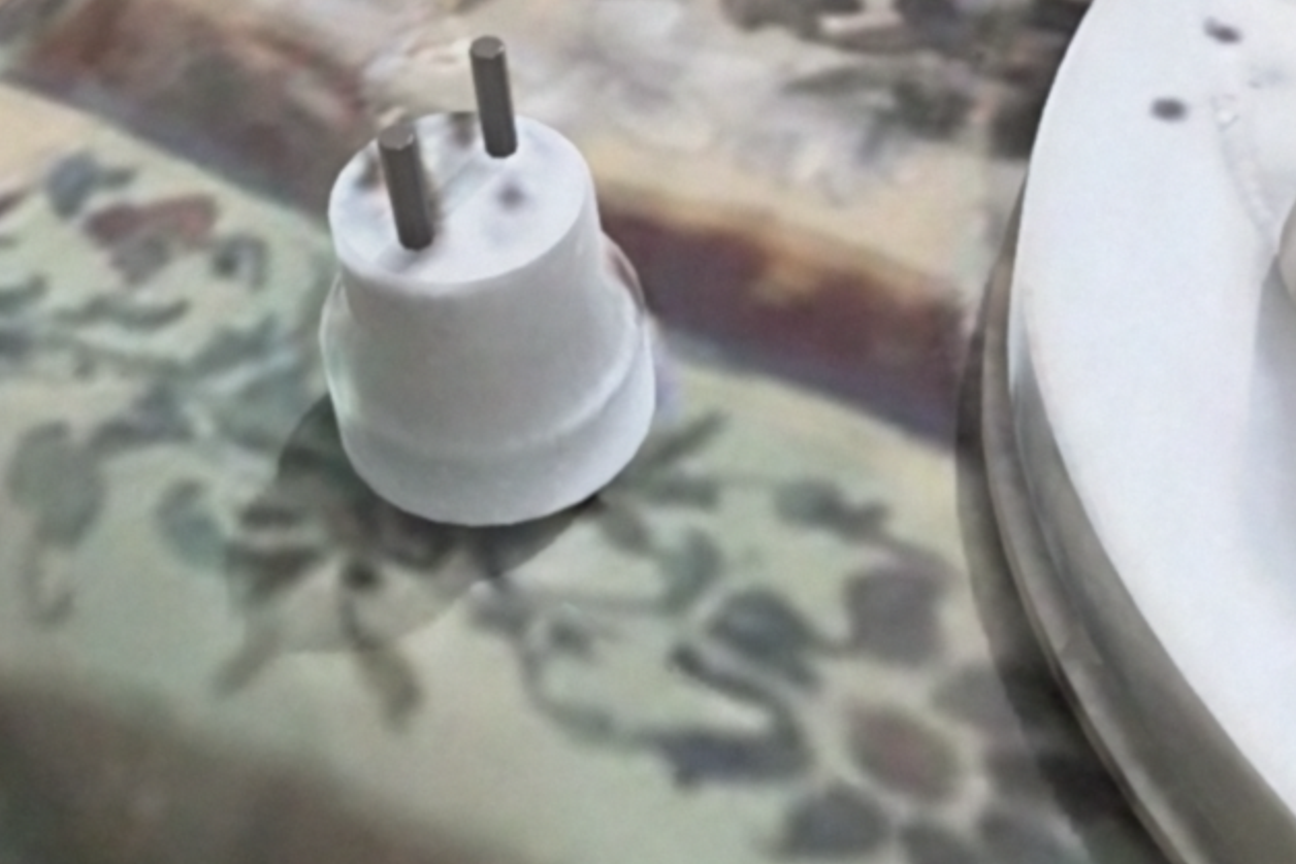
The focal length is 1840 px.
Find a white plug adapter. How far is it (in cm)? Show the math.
Pixel: (446, 372)
Edges: (324, 363), (604, 234)
Span in the image = √((604 − 324)² + (363 − 234)²) = 308 px
True span ≈ 4.0 cm
Distance = focal length × true span ÷ span in the image = 1840 × 4.0 ÷ 308 = 23.9 cm
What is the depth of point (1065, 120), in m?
0.252
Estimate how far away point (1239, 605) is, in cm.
19.7
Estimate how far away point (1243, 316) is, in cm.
22.6
